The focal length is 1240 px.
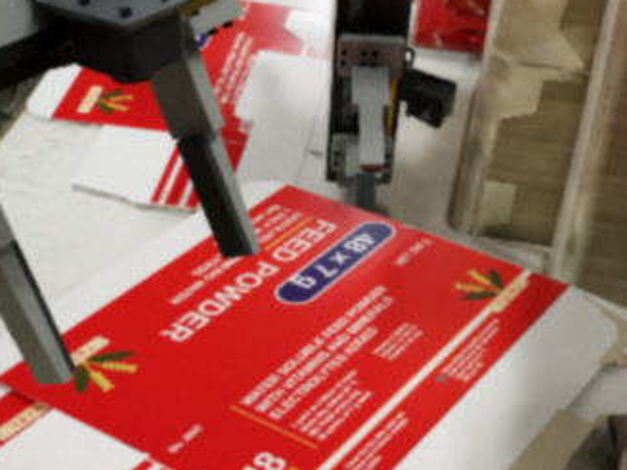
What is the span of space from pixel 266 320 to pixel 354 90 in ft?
0.562

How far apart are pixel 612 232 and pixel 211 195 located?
13.08 inches

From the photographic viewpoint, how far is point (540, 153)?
77.0 centimetres

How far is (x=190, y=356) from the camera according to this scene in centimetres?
59.5

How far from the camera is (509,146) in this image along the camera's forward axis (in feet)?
2.528

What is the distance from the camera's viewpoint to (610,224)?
0.694 metres

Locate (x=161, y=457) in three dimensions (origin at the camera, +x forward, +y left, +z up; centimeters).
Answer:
(53.2, 6.5, -9.6)

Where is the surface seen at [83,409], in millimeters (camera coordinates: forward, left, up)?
(561, 103, -79)

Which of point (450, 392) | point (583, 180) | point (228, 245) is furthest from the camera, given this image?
point (583, 180)

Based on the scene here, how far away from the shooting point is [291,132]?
2.966 feet

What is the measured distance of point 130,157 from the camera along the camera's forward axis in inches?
34.10

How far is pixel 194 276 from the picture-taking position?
2.152ft

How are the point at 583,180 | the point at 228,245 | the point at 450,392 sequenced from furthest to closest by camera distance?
the point at 583,180
the point at 450,392
the point at 228,245

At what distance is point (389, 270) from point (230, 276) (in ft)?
0.275

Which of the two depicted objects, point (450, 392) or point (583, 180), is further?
point (583, 180)

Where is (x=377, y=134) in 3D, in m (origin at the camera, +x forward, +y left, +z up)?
(0.705, -0.036, 0.056)

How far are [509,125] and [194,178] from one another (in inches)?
14.36

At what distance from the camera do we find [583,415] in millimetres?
568

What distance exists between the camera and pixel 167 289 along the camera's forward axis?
2.117 ft

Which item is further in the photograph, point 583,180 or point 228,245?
point 583,180

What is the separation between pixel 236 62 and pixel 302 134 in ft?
0.394
